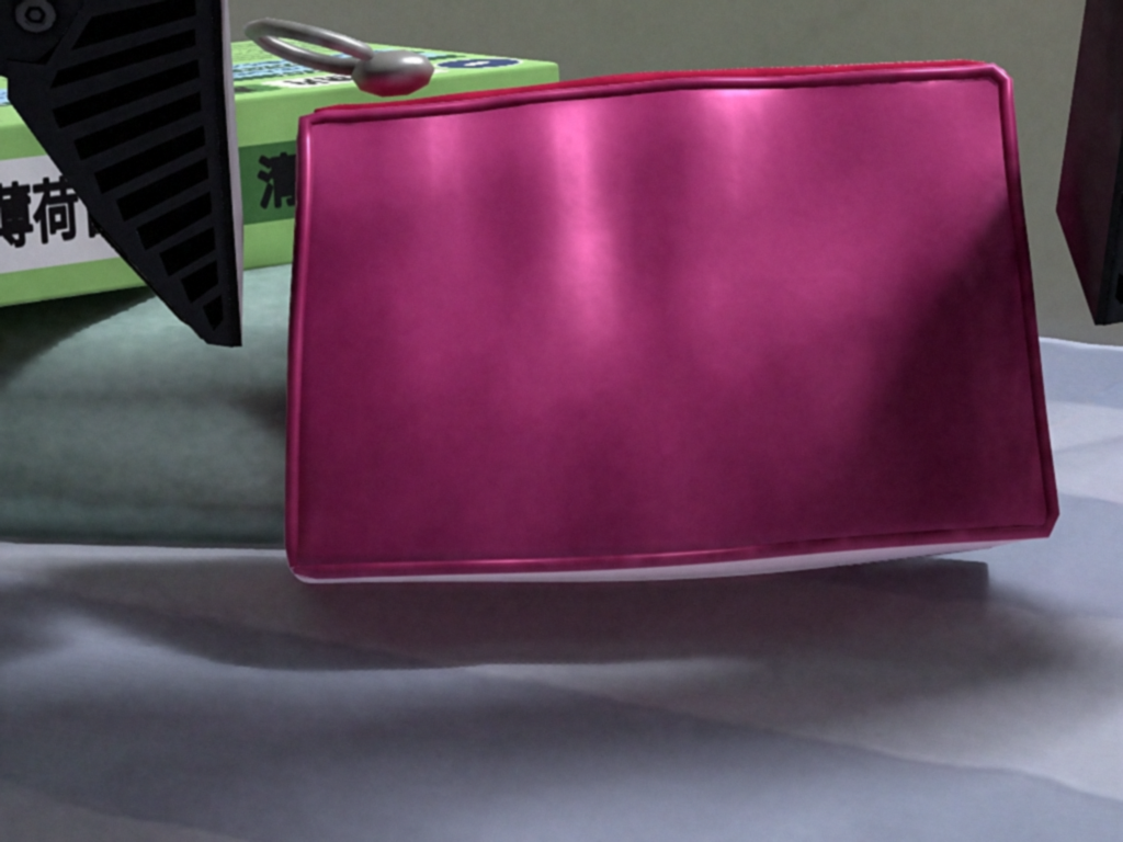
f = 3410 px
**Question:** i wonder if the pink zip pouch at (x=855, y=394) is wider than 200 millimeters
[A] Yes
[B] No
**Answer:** B

